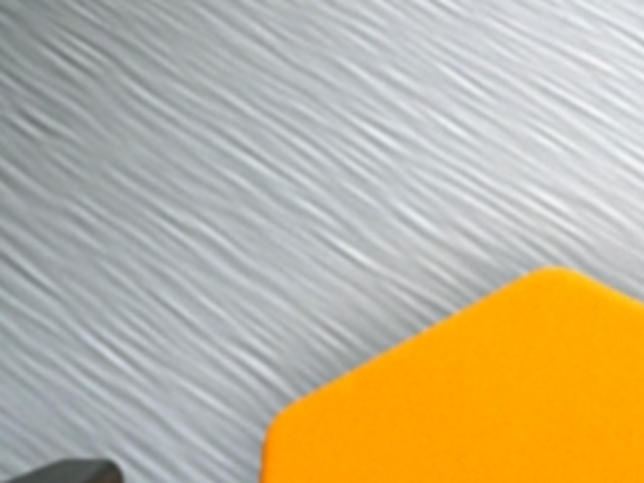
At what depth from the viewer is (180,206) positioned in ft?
0.484

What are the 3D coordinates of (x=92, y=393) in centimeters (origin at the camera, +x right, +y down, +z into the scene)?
(-2.0, 1.3, 14.0)

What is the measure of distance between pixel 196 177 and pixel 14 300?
0.020m

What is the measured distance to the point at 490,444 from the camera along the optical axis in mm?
118

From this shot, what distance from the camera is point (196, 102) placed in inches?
6.02

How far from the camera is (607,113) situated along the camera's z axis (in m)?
0.147

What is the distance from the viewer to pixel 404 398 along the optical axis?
120mm

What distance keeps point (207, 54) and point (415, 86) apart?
21mm

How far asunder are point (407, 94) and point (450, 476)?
47 mm

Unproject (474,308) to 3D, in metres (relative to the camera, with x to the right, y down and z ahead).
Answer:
(0.012, 0.005, 0.123)

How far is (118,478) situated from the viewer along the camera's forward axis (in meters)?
0.110

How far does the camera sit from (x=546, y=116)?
0.485ft

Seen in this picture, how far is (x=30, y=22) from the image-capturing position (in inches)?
6.28

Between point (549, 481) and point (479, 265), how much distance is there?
1.18 inches

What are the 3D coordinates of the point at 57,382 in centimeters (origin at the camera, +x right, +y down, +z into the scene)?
(-2.3, 1.2, 14.0)

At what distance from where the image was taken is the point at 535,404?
0.389 feet
